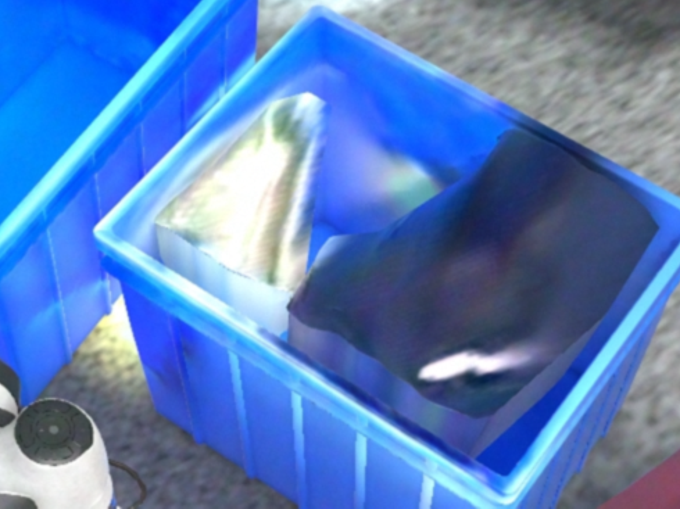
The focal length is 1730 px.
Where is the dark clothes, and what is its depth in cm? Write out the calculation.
Pixel: (418, 294)
Endpoints: (391, 224), (584, 347)
Apparent size = sqrt((584 - 391)^2 + (347 - 224)^2) = 229 px
Physical size: about 32.7 cm
Depth = focal length * physical size / apparent size = 1730 * 32.7 / 229 = 247.0 cm
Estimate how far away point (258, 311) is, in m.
2.548
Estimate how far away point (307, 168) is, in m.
2.602
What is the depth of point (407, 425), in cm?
229.0
